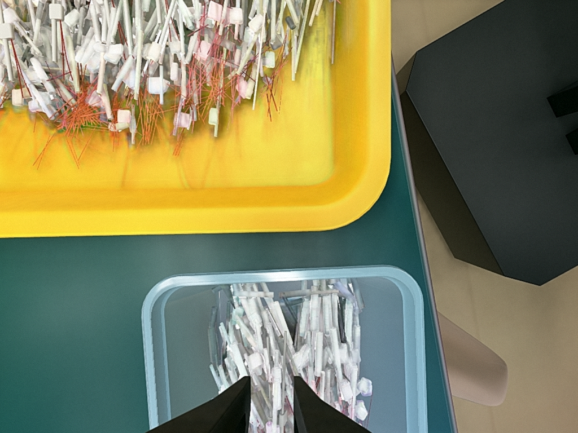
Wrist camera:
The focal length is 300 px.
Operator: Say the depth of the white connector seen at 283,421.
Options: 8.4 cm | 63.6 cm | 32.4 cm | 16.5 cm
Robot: 16.5 cm
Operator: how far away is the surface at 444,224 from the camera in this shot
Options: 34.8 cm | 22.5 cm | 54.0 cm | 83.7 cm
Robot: 83.7 cm
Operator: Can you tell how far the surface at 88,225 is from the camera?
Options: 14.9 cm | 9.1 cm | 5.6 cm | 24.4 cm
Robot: 14.9 cm
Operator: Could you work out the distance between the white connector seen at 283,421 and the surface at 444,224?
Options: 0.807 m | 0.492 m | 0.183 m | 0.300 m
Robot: 0.807 m
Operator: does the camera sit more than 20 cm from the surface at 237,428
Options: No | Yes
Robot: No
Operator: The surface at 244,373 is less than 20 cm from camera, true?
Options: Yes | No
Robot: Yes
